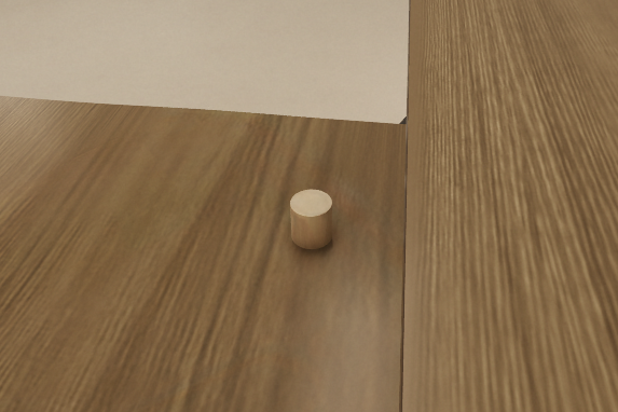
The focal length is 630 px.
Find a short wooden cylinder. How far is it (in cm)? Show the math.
Pixel: (303, 211)
Edges: (311, 189), (311, 249)
Apparent size = 249 - 189 = 60 px
True size ~ 4.0 cm
Depth = focal length * true size / apparent size = 630 * 4.0 / 60 = 42.0 cm
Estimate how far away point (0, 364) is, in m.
0.36
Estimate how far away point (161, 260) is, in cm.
42.8
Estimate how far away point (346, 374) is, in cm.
35.2
